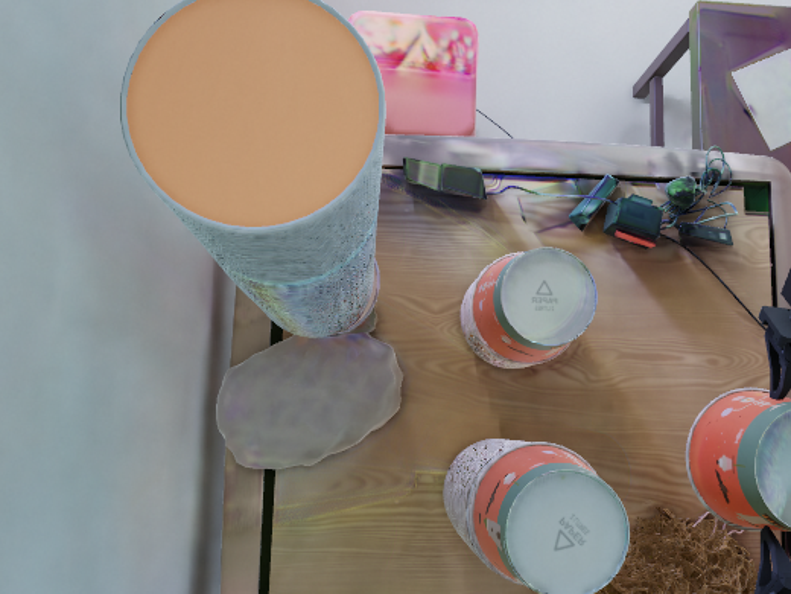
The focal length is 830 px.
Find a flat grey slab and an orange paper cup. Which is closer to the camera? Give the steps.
Flat grey slab: at (320, 395), depth: about 121.0 cm
Orange paper cup: at (581, 523), depth: about 84.7 cm
Compare the depths: 84.7 < 121.0
Closer: orange paper cup
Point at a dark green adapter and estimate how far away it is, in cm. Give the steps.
Pixel: (446, 183)
Edges: (403, 171), (485, 184)
Apparent size = sqrt((485 - 403)^2 + (184 - 171)^2) = 83 px
Actual size: about 13.2 cm
Distance = focal length * actual size / apparent size = 830 * 13.2 / 83 = 132.0 cm
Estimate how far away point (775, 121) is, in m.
1.778
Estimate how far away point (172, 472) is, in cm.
109.7
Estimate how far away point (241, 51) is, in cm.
52.4
